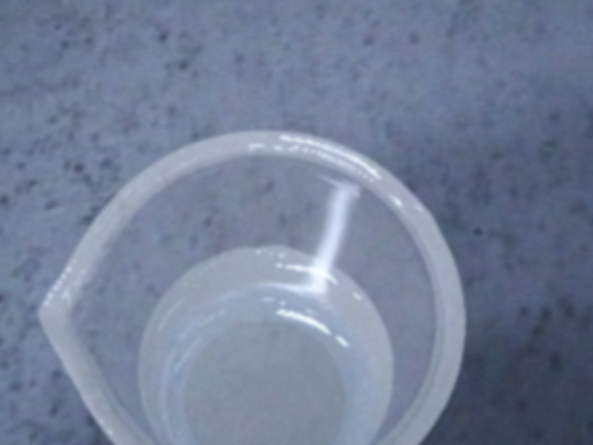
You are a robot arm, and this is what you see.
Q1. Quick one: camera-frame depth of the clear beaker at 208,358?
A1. 0.12 metres.

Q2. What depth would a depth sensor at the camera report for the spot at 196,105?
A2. 0.17 metres.

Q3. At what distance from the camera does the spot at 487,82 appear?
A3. 0.18 metres.

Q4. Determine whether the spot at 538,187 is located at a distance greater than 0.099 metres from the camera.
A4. Yes.

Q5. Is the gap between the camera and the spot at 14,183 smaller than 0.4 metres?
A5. Yes.

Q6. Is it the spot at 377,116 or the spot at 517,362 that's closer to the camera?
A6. The spot at 517,362.

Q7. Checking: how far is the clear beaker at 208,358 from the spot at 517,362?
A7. 0.07 metres.

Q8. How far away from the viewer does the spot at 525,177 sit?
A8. 0.17 metres.

